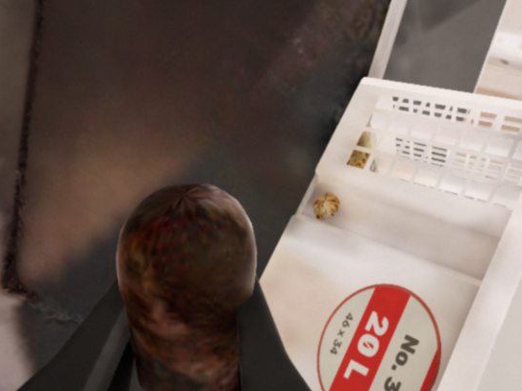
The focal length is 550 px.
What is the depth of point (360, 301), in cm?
38.5
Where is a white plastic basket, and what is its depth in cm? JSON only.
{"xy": [351, 291], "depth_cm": 39.1}
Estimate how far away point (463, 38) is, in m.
1.370
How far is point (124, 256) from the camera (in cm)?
10.0
